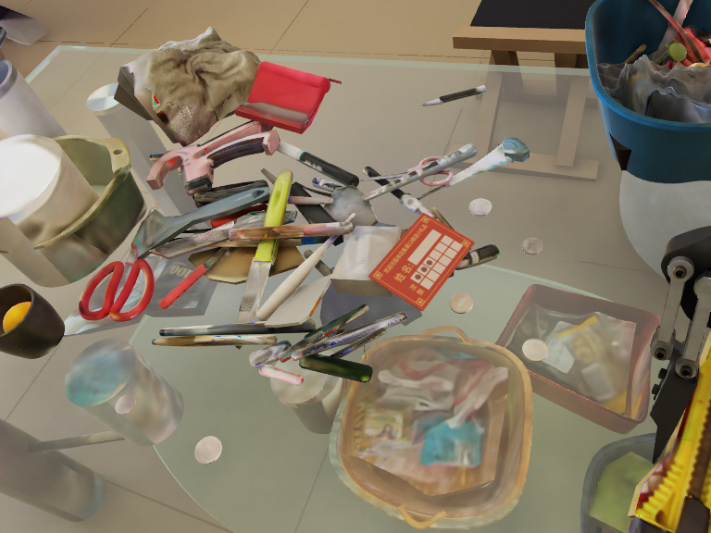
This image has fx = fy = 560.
Which one is farther, camera-wise: the beige cloth at (192, 92) or the green pot at (98, 229)?

beige cloth

farther from camera: the white paper roll at (38, 213) than the red holder at (293, 102)?

no

Determine whether point (491, 22) is located at a distance greater than 200 cm from the camera.

no

